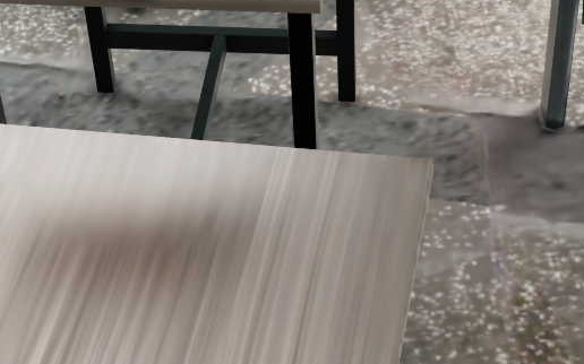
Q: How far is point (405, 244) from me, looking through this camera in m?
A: 1.02 metres
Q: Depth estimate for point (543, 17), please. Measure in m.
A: 1.84 metres
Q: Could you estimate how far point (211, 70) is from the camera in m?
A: 1.67 metres
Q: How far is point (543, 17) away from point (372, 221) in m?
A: 0.87 metres
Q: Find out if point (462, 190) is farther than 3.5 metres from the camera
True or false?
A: false
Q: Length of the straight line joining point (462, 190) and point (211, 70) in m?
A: 0.29 metres
